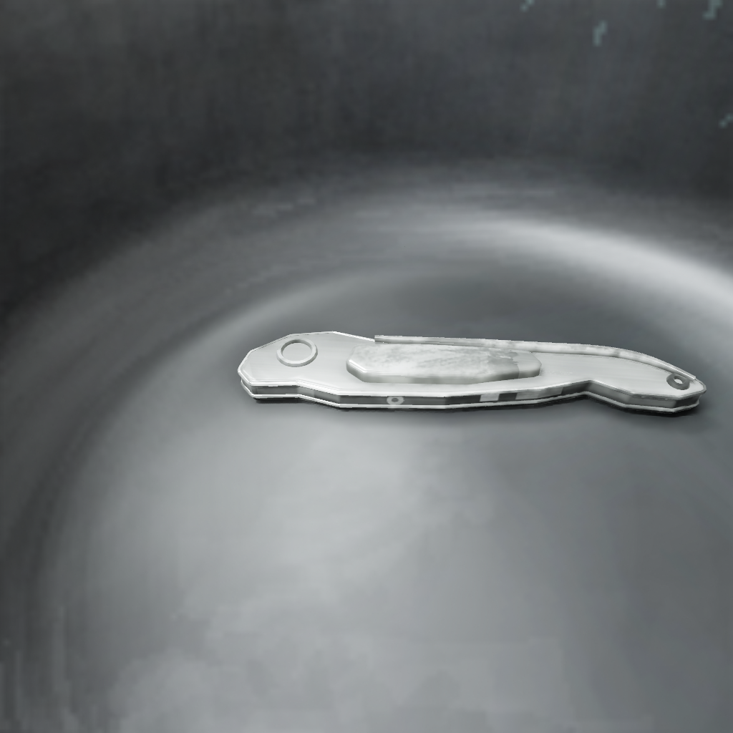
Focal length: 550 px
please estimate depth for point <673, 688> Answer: 10.0 centimeters.
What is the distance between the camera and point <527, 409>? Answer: 14.8 centimeters.
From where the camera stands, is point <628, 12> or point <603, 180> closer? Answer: Point <628, 12>.
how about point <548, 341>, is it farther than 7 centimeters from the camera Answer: Yes.
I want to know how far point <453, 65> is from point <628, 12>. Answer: 5.1 centimeters.
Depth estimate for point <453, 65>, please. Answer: 17.4 centimeters.
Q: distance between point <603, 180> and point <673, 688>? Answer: 15.0 centimeters.
